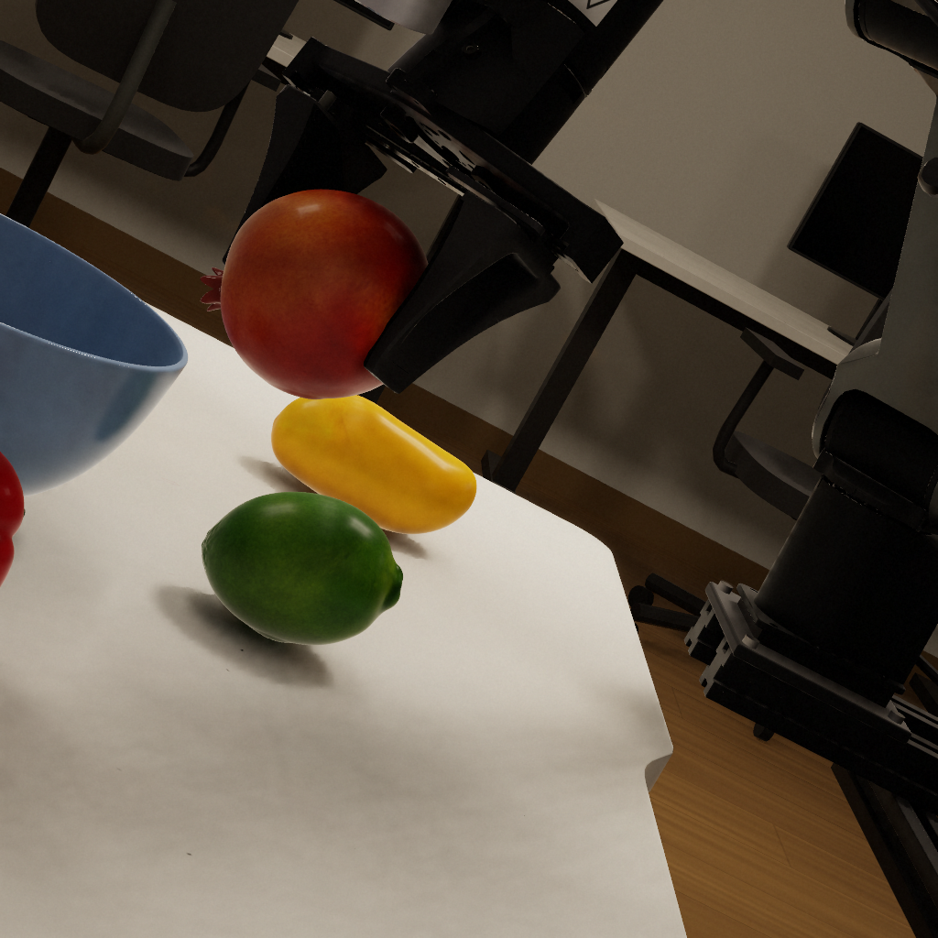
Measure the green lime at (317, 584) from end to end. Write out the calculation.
True span: about 7.7 cm
Edges: (246, 501), (359, 633)
Apparent span = sqrt((359 - 246)^2 + (633 - 501)^2) = 174 px
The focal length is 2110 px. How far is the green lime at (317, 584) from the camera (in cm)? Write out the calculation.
Depth = focal length * true span / apparent span = 2110 * 7.7 / 174 = 93.4 cm
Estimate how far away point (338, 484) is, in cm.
118.9
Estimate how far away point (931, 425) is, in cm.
114.9
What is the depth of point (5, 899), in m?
0.615
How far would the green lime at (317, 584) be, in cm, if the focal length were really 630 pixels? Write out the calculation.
Depth = focal length * true span / apparent span = 630 * 7.7 / 174 = 27.9 cm
